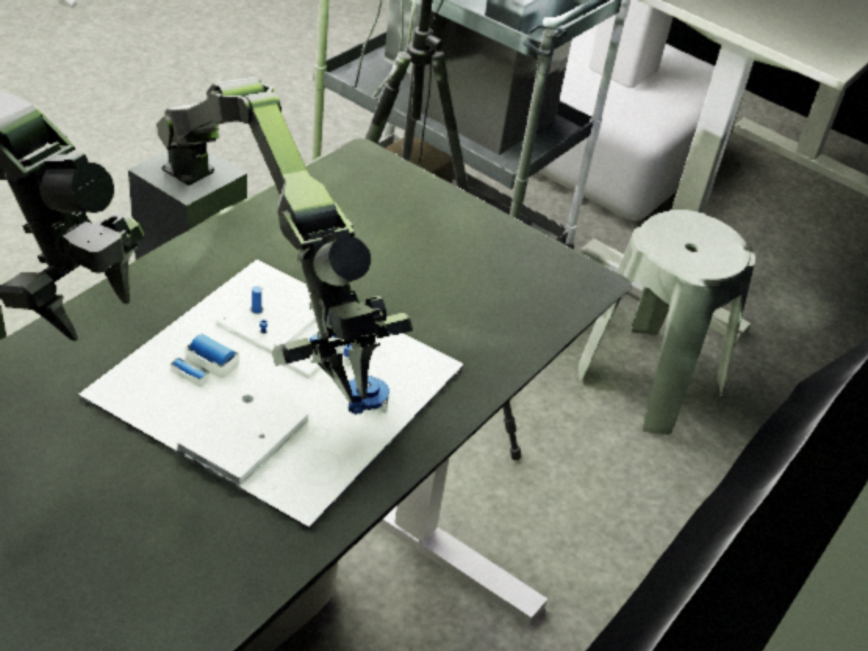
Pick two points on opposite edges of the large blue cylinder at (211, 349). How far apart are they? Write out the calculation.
True size ≈ 6.0 cm
Edges: (192, 340), (229, 359)
Apparent size = √((229 - 192)² + (359 - 340)²) = 42 px
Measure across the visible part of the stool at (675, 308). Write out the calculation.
True size ≈ 55.3 cm
Edges: (646, 431), (699, 213)
Apparent size = √((699 - 646)² + (431 - 213)²) = 224 px
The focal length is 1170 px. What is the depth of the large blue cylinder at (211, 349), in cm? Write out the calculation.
Distance from the camera = focal length × true size / apparent size = 1170 × 6.0 / 42 = 167.1 cm
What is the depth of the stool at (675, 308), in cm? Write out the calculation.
Distance from the camera = focal length × true size / apparent size = 1170 × 55.3 / 224 = 288.8 cm
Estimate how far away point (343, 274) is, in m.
1.483
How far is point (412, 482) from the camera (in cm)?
156.9
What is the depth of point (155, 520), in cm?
146.2
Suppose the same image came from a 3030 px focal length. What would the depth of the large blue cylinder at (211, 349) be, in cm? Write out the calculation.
Distance from the camera = focal length × true size / apparent size = 3030 × 6.0 / 42 = 432.9 cm
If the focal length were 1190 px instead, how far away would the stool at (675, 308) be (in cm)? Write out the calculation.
Distance from the camera = focal length × true size / apparent size = 1190 × 55.3 / 224 = 293.8 cm
